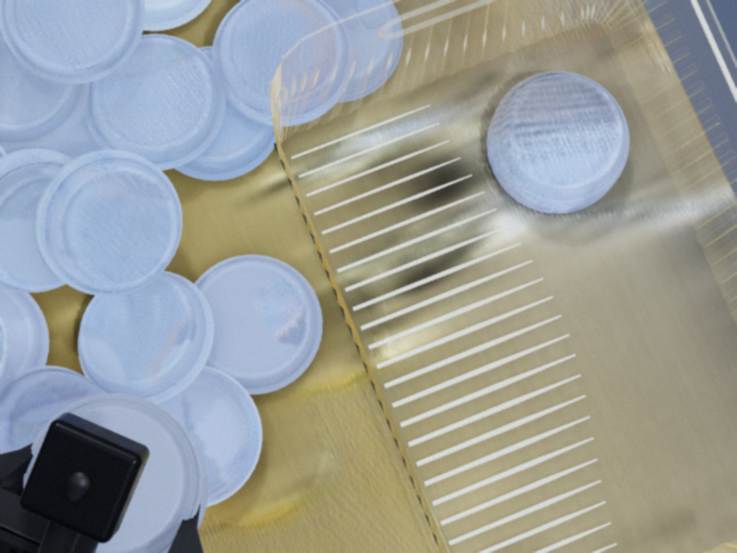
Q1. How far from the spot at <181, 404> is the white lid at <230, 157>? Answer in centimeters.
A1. About 15.0 centimetres, straight-line.

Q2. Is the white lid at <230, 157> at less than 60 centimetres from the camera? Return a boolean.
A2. False

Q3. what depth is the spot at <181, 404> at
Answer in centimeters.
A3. It's about 108.4 centimetres away.

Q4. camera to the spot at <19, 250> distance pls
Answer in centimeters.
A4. Estimated at 104.6 centimetres.

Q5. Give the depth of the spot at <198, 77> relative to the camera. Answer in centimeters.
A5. It's roughly 108.4 centimetres from the lens.

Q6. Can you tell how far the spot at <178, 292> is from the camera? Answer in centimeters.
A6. It's roughly 106.2 centimetres from the lens.

